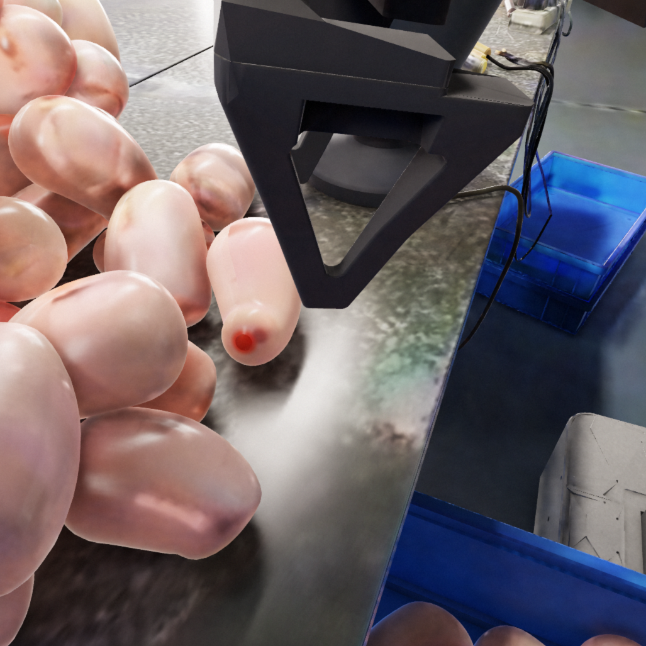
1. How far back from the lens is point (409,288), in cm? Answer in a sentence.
From where the picture was taken, point (409,288) is about 44.5 cm away.
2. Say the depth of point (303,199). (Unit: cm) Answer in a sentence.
Looking through the camera, point (303,199) is about 13.0 cm away.
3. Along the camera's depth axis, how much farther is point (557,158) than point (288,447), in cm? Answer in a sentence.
Subtracting the depth of point (288,447) from that of point (557,158) gives 151.5 cm.
